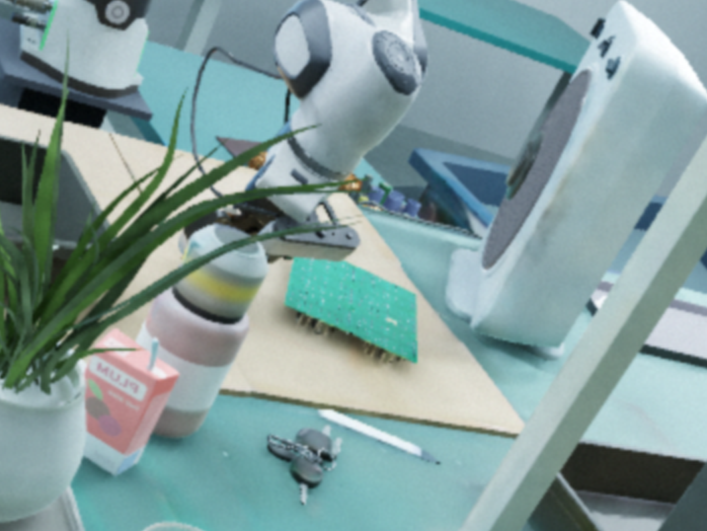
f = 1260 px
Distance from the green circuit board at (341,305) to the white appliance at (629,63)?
Straight line: 0.46m.
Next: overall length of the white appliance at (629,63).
0.44m.
